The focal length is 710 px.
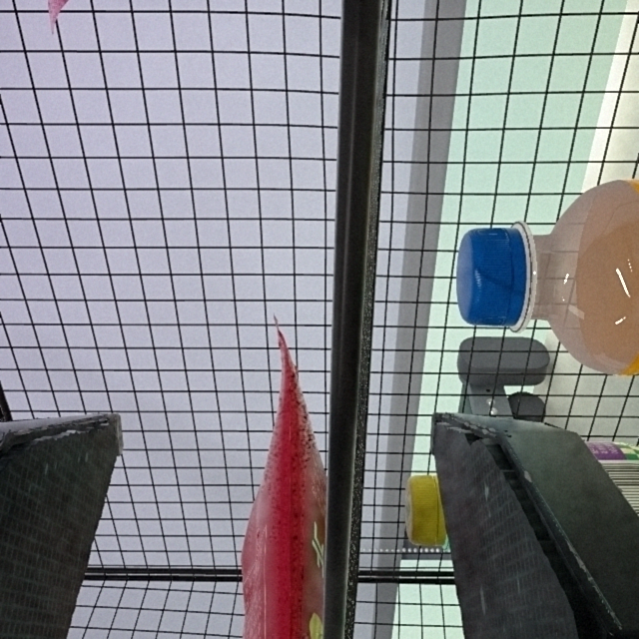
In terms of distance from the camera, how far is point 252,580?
0.731 feet

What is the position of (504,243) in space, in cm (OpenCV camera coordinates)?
(5.2, -2.1, 19.7)

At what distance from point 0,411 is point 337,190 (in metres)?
0.296

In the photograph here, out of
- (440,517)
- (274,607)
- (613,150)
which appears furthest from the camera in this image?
(613,150)

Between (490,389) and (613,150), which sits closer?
(613,150)

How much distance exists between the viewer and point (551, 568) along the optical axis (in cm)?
4.9

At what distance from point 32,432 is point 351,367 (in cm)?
3.4

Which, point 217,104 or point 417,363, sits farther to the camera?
point 417,363

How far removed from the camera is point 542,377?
617mm

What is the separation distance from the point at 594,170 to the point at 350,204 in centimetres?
50.7

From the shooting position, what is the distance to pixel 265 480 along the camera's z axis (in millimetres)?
239

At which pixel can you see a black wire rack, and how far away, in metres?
(350, 354), 0.080 metres

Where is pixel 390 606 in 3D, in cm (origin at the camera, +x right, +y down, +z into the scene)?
(11.0, 44.1, 108.8)

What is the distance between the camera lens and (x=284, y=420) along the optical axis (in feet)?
0.791

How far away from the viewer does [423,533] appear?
0.296 metres

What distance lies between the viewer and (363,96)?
0.064 meters

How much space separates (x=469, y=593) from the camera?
0.073 metres
